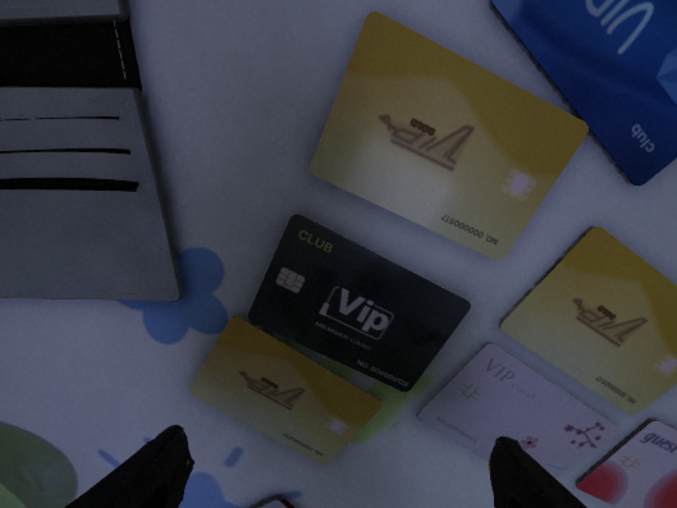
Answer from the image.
Operator: Would the hand remain short of the white card at pixel x=673, y=461 following a 9.8 centimeters forward move along its axis?
Robot: nope
Operator: I'm aiming for the pale pink floral card at pixel x=524, y=394: left or right from here?
Robot: right
Operator: Is the gripper lined up with the black vip card at pixel x=390, y=302 to within 4 centimeters?
Robot: yep
Operator: In the gripper's own coordinates, how far up or down is the white card at pixel x=673, y=461 from its approach axis?
Robot: down 6.7 centimeters
Operator: From the fingertips, how would one move along the gripper's axes to arrive at point x=506, y=200?
Robot: right 6.2 centimeters, up 5.8 centimeters, forward 6.5 centimeters
